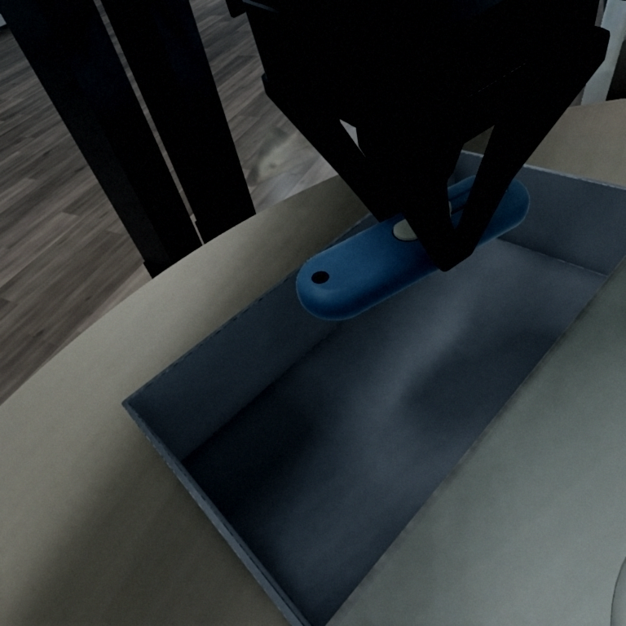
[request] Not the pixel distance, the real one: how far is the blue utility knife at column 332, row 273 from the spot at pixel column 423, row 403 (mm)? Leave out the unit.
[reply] 96
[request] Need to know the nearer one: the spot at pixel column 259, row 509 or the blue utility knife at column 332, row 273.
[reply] blue utility knife at column 332, row 273
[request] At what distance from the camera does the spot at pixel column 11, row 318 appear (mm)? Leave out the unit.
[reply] 1510
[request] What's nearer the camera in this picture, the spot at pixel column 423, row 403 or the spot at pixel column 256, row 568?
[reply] spot at pixel column 256, row 568
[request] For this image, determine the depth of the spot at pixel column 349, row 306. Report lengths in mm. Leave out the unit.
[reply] 163
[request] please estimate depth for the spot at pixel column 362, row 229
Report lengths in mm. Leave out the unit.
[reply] 255
